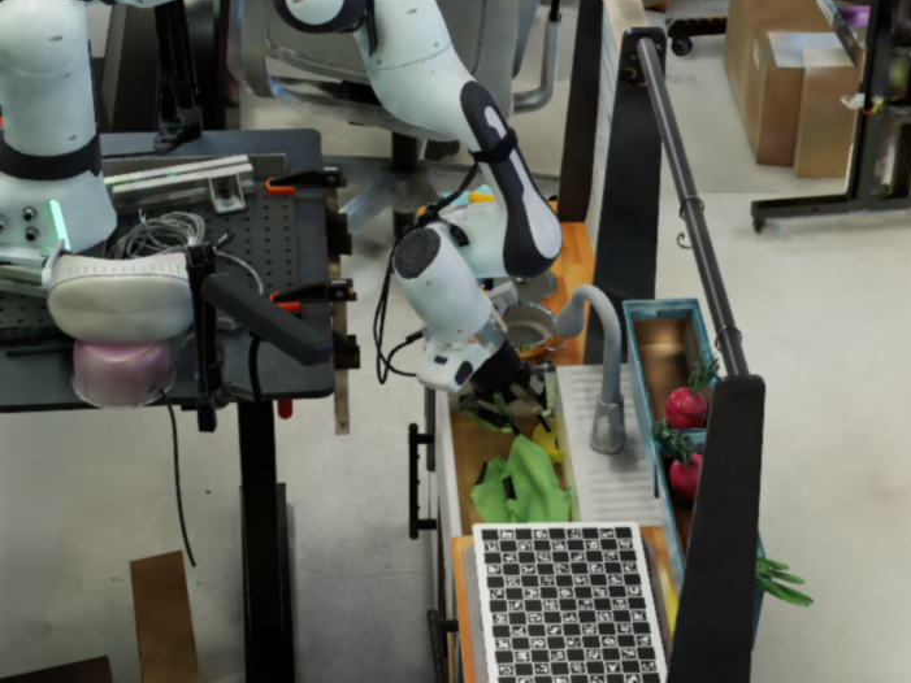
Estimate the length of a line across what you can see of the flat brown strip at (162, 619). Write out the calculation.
Actual size ≈ 7.7 cm
Edges: (135, 622), (190, 616)
Size in the image = sqrt((190 - 135)^2 + (622 - 616)^2) = 55 px
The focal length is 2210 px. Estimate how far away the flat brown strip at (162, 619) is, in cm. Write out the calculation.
Distance from the camera = focal length * actual size / size in the image = 2210 * 7.7 / 55 = 309.4 cm
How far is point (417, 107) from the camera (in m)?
2.707
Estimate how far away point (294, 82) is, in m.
3.832
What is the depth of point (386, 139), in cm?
446.6
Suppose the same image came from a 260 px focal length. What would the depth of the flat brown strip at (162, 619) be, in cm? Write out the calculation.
Distance from the camera = focal length * actual size / size in the image = 260 * 7.7 / 55 = 36.4 cm
